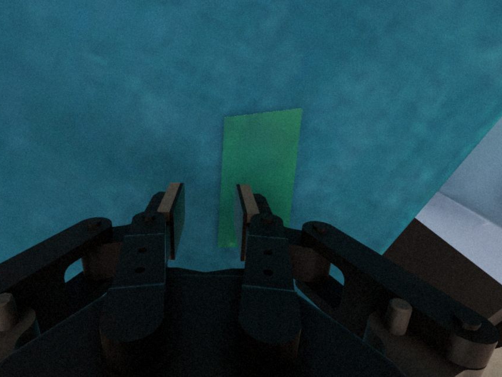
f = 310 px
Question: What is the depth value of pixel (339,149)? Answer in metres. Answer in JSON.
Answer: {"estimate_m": 0.19}

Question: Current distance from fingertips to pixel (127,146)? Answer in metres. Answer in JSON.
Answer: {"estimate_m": 0.07}

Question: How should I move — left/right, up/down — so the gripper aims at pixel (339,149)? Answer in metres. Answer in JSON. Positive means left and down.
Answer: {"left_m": -0.08, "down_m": -0.02}

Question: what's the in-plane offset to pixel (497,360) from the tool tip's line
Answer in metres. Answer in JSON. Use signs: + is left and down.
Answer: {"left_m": -0.20, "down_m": 0.13}

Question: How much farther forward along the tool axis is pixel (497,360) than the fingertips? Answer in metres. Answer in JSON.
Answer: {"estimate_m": 0.02}

